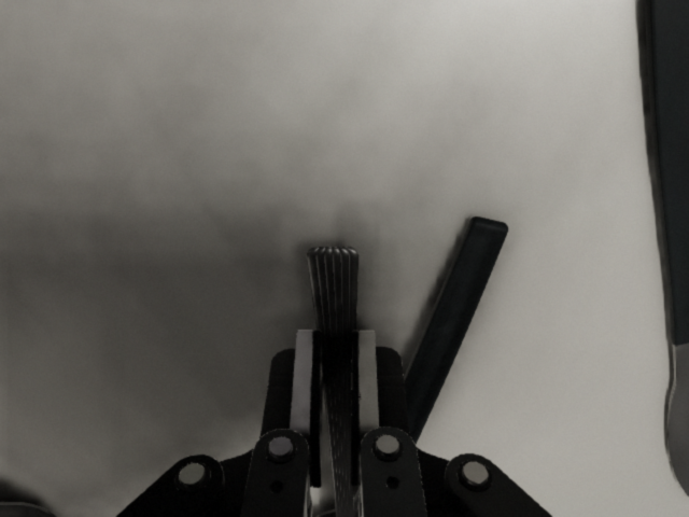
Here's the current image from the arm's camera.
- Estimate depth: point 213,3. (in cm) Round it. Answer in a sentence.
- From where the picture was taken, point 213,3 is about 12 cm away.
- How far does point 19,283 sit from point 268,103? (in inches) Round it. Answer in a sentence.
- Measured point to point, point 268,103 and point 19,283 are 4 in apart.
